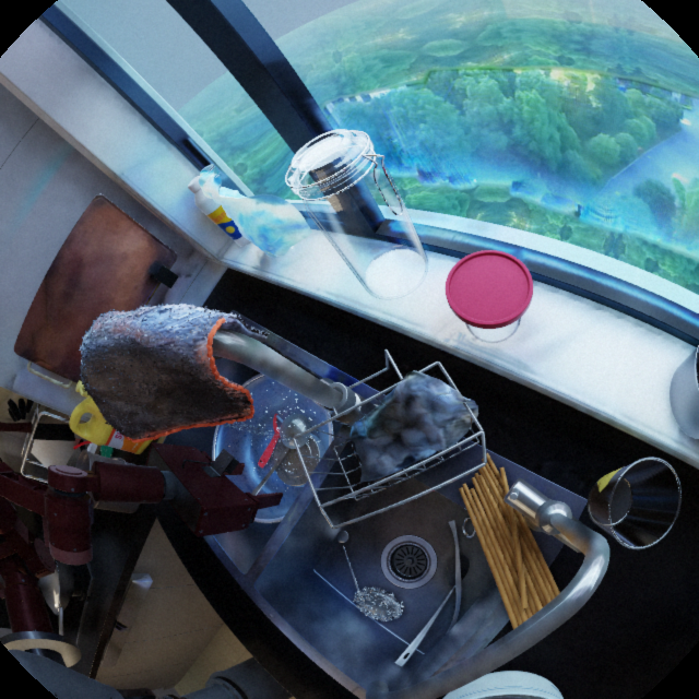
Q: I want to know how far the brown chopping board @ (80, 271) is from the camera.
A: 459 millimetres or so.
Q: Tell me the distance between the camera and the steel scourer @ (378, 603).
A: I'd say 454 millimetres.
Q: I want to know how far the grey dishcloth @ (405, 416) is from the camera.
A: Roughly 308 millimetres from the viewpoint.
